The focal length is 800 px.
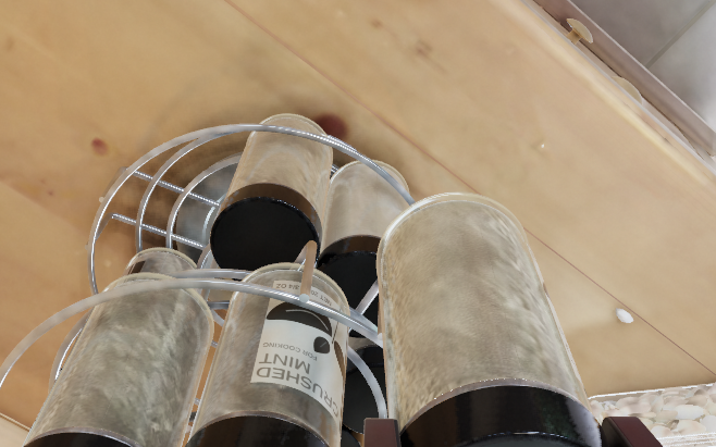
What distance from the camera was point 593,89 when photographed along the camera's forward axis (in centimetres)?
39.7

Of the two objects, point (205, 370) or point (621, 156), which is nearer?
point (621, 156)

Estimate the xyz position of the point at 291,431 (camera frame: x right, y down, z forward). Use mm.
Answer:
(-17, 54, 209)

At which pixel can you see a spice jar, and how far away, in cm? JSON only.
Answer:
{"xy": [445, 303], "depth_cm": 17.5}

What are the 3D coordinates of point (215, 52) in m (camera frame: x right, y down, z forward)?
(-0.069, -0.084, 0.393)

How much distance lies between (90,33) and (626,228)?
29.5cm

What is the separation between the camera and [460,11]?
380 mm

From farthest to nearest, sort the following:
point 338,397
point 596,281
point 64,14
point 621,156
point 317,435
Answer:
point 596,281, point 621,156, point 64,14, point 338,397, point 317,435

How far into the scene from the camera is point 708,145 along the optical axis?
1.22m

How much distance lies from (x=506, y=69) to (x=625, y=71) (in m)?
0.85

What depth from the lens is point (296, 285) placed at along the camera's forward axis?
0.27 metres

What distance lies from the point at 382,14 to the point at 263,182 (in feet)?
0.37

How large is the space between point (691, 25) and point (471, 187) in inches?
38.93

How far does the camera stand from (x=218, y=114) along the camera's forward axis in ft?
1.34

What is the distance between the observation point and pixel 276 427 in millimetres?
208

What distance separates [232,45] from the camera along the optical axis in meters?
0.39

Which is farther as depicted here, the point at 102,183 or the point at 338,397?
the point at 102,183

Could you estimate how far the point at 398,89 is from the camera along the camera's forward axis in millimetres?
399
